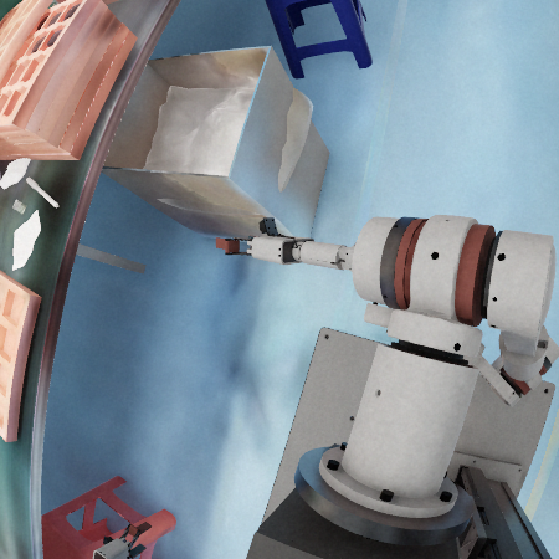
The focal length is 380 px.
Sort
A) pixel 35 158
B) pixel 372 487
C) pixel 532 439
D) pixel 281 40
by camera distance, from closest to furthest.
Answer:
pixel 372 487 → pixel 532 439 → pixel 35 158 → pixel 281 40

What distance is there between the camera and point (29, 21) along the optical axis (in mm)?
576

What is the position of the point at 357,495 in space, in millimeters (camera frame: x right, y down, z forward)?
(56, 165, 249)

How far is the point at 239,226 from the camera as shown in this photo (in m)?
1.187

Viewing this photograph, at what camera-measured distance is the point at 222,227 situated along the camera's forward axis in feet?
4.093

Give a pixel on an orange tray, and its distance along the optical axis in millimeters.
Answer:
[13, 308], 683 millimeters

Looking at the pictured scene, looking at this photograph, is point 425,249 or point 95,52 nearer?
point 425,249

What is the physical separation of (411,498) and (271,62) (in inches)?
35.58

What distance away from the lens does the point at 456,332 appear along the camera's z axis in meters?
0.264

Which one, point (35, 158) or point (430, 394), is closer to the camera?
point (430, 394)

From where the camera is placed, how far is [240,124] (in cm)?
91.1

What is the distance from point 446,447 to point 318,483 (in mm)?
106

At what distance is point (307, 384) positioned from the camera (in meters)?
0.843

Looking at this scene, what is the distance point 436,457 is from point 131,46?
0.936 meters

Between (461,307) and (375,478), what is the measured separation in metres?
0.152

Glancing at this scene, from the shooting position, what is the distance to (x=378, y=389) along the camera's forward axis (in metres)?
0.286

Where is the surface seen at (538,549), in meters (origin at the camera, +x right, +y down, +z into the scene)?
(0.364, 0.407, 0.354)

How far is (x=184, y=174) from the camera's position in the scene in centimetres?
80.2
